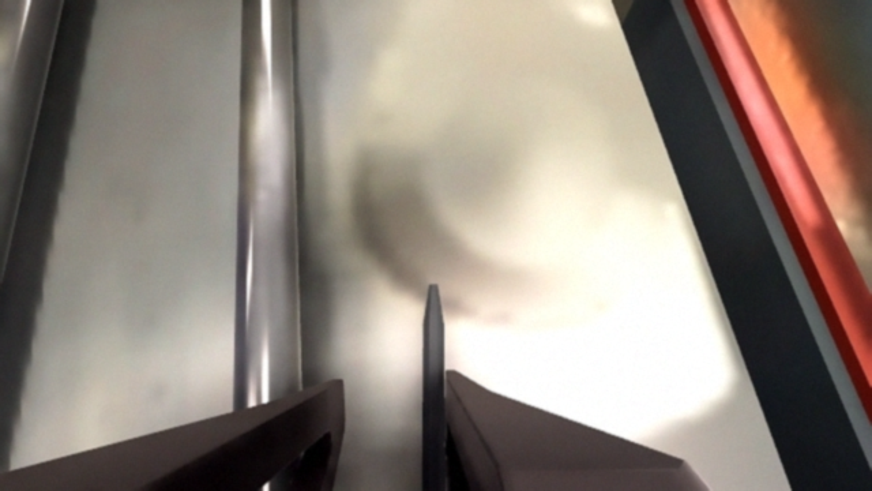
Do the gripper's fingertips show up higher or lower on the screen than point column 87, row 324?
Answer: lower
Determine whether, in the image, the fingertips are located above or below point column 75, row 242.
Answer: below
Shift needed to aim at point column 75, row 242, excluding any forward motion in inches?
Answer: left 4.4, up 1.4
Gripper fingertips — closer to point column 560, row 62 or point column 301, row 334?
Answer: point column 301, row 334
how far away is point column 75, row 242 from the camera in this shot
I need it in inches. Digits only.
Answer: 5.7
